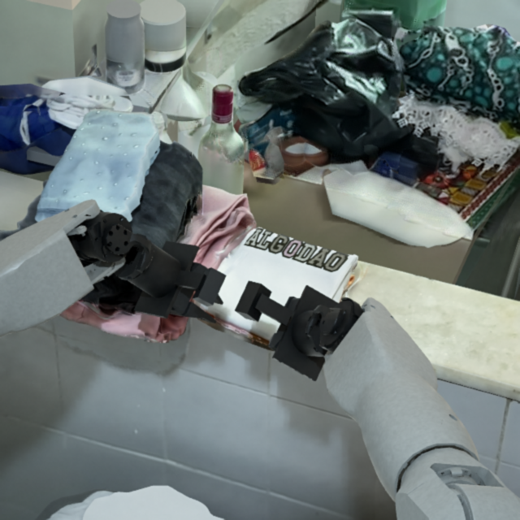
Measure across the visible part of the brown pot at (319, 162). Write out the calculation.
True size ≈ 5.9 cm
Opposite edges: (303, 151), (330, 163)
Size in pixels = sqrt((330 - 303)^2 + (163 - 151)^2) = 30 px
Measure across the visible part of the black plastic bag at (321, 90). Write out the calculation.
True size ≈ 26.4 cm
Opposite edges: (301, 43), (357, 173)
Size in pixels = sqrt((357 - 301)^2 + (173 - 43)^2) = 142 px
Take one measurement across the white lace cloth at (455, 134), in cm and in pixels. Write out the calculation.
True size ≈ 12.0 cm
Opposite edges: (443, 170), (465, 110)
Size in pixels = sqrt((465 - 443)^2 + (170 - 110)^2) = 64 px
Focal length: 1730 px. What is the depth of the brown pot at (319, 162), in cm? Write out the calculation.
Depth = focal length * true size / size in pixels = 1730 * 5.9 / 30 = 340.2 cm
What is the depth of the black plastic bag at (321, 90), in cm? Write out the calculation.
Depth = focal length * true size / size in pixels = 1730 * 26.4 / 142 = 321.6 cm
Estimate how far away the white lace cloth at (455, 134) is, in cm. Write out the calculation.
Depth = focal length * true size / size in pixels = 1730 * 12.0 / 64 = 324.4 cm
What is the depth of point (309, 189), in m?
3.24
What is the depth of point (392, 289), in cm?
240.4
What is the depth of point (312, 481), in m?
2.55
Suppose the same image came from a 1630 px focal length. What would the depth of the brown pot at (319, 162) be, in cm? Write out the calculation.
Depth = focal length * true size / size in pixels = 1630 * 5.9 / 30 = 320.6 cm
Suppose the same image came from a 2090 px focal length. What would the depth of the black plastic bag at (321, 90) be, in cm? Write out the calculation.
Depth = focal length * true size / size in pixels = 2090 * 26.4 / 142 = 388.6 cm
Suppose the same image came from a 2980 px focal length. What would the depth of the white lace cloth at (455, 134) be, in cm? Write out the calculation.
Depth = focal length * true size / size in pixels = 2980 * 12.0 / 64 = 558.8 cm
